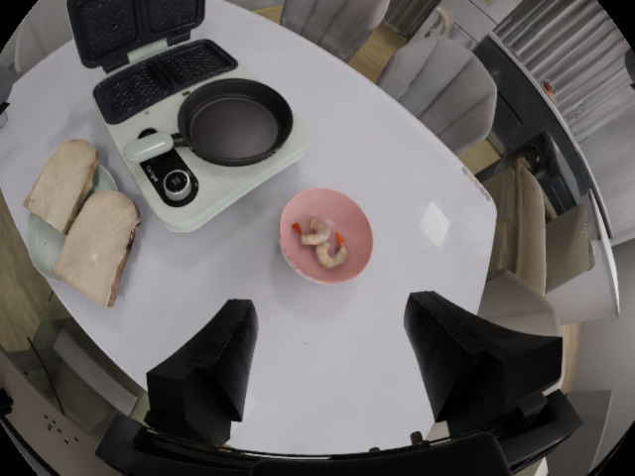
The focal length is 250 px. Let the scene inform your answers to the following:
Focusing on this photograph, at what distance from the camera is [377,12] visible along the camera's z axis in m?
0.728

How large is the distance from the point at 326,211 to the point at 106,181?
344mm

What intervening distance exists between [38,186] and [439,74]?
4.000ft

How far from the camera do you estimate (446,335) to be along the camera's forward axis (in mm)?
76

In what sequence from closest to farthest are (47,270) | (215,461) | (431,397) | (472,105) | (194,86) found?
(215,461), (431,397), (47,270), (194,86), (472,105)

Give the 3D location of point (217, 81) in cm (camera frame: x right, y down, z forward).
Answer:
(-15.1, -23.6, 31.1)

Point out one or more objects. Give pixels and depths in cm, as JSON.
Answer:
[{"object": "shrimp", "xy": [322, 251], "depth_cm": 34.9}, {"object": "bread slice", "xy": [70, 167], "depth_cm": 23.0}, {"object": "black round frying pan", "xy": [229, 135], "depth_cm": 32.4}]

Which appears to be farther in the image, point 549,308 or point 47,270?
point 549,308

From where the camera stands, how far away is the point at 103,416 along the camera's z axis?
0.427 m

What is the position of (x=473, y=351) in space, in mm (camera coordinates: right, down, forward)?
(47, 34, 60)

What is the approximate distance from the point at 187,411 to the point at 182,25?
0.561m

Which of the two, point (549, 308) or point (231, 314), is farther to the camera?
point (549, 308)

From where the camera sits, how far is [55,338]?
1.429 ft

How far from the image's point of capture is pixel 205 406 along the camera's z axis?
0.071 m

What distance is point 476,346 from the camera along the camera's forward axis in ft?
0.206

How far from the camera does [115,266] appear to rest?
0.228 m

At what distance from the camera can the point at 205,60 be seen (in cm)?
34.7

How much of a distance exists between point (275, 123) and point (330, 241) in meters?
0.200
